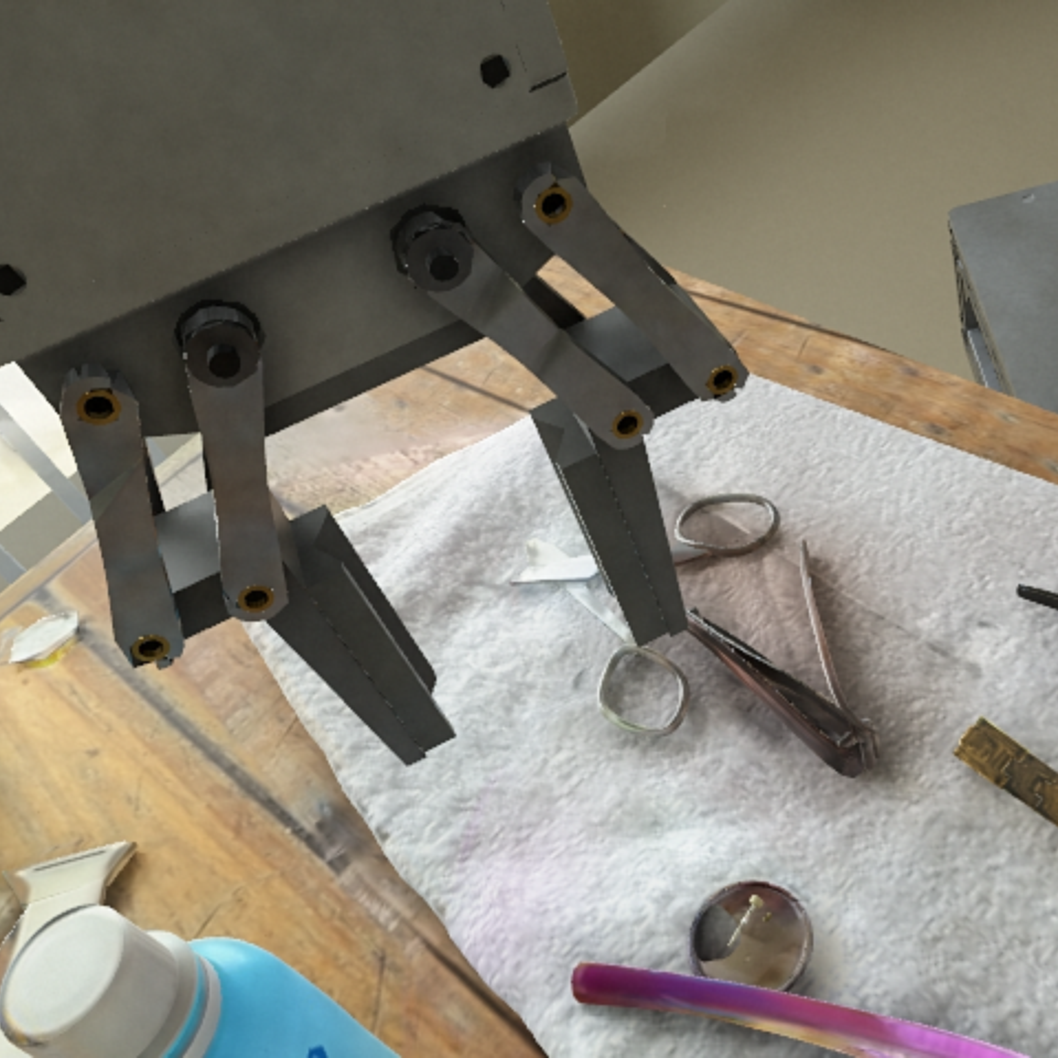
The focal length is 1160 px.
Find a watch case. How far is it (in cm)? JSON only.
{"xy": [790, 937], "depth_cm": 24.1}
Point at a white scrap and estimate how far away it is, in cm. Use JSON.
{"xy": [29, 646], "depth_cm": 40.4}
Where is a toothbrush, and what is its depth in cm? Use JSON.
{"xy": [799, 1010], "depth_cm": 22.2}
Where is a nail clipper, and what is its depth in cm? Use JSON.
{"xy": [832, 715], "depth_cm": 26.6}
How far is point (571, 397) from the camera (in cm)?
20.1
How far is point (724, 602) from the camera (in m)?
0.310
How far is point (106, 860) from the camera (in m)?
0.326
